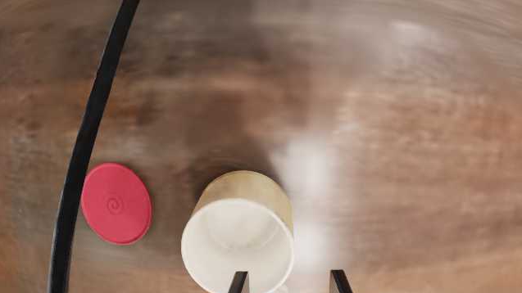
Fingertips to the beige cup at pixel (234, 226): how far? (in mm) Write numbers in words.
One hundred thirty-one millimetres
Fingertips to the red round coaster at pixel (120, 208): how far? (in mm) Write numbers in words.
Two hundred five millimetres
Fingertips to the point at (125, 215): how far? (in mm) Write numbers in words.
Two hundred one millimetres
